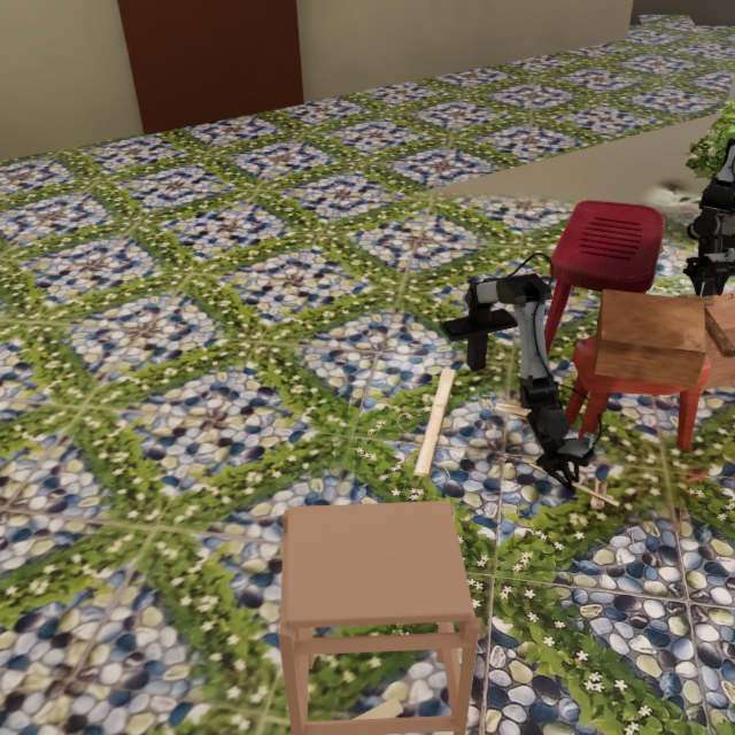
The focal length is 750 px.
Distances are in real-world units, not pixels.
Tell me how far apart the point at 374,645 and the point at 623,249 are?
1.51 meters

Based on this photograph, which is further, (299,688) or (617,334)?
(617,334)

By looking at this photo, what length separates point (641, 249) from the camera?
2.16 m

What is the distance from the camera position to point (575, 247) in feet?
7.17

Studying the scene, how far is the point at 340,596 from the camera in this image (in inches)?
42.09

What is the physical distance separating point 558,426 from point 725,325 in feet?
2.14

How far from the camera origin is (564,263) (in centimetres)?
210.8

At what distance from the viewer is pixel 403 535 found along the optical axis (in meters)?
1.16

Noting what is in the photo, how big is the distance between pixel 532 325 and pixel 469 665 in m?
0.87

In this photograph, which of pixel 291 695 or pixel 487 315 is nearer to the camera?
pixel 291 695

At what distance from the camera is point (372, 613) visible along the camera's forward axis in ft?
3.43

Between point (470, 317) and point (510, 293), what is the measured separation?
0.39 meters

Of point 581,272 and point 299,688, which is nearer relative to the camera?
point 299,688

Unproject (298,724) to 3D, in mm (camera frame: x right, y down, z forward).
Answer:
(-109, 558, 1178)

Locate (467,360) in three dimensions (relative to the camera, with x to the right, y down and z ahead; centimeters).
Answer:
(30.0, -2.2, 224.7)

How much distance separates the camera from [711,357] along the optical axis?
2.05 m

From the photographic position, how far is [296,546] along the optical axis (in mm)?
1146
